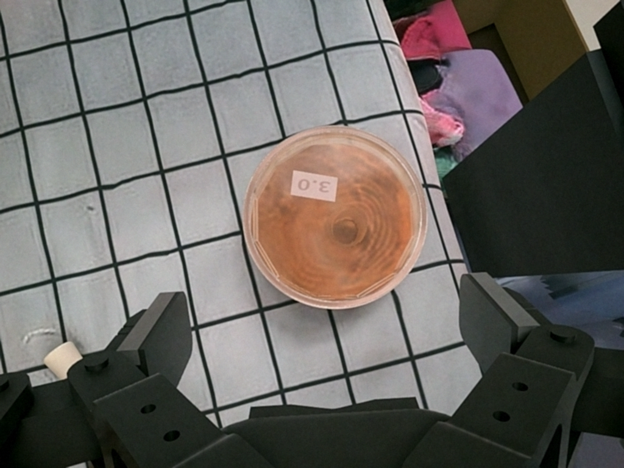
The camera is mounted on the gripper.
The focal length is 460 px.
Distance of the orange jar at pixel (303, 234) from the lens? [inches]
About 8.3 in
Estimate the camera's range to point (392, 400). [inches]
About 3.4 in
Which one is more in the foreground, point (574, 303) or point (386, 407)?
Point (386, 407)
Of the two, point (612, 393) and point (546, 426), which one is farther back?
Point (612, 393)
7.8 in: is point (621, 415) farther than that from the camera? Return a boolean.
False
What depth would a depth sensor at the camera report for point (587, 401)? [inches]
About 3.8 in
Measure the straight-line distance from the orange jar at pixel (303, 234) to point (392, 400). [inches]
About 5.1 in
